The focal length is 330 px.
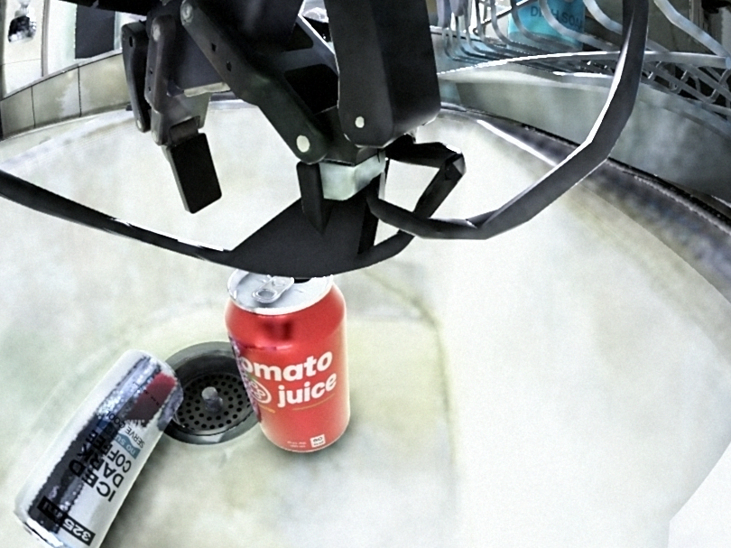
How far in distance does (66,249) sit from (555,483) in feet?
1.078

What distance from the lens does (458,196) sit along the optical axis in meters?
0.245

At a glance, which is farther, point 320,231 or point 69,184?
point 69,184

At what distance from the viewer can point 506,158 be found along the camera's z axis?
0.146 meters

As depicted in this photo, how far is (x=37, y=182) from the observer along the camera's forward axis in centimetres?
14.7

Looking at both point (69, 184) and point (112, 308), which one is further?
point (112, 308)

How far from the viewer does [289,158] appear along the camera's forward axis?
249 millimetres

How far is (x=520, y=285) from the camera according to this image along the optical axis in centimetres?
13.1

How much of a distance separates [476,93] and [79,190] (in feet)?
1.051

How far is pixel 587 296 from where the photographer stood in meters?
0.080

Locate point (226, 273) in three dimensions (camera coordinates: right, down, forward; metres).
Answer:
(-0.138, 0.000, 0.311)

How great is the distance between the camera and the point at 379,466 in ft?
0.638

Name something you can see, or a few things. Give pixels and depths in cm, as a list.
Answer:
- gray dish rack (675, 137): 5.9 cm
- coffee can (123, 430): 14.5 cm

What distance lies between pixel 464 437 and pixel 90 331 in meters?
0.316

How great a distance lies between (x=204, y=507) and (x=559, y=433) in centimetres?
19.9

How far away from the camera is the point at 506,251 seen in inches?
5.86

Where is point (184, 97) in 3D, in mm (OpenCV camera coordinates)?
(-78, -74, 112)
